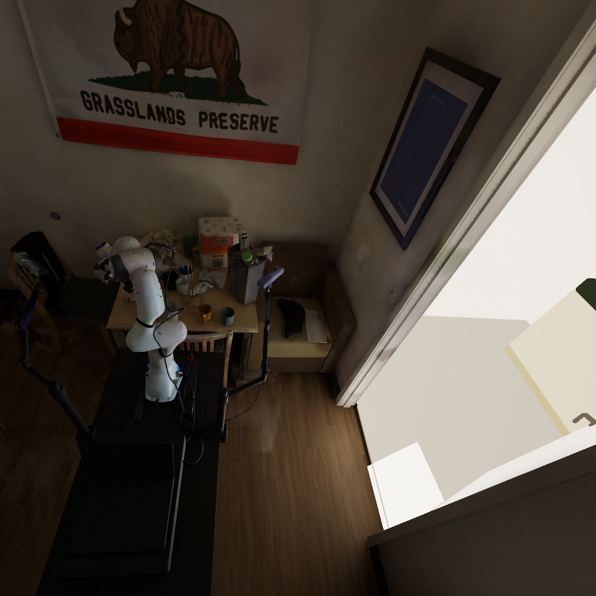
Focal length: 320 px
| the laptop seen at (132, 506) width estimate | 1.1 feet. |
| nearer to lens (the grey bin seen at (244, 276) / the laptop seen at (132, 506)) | The laptop. |
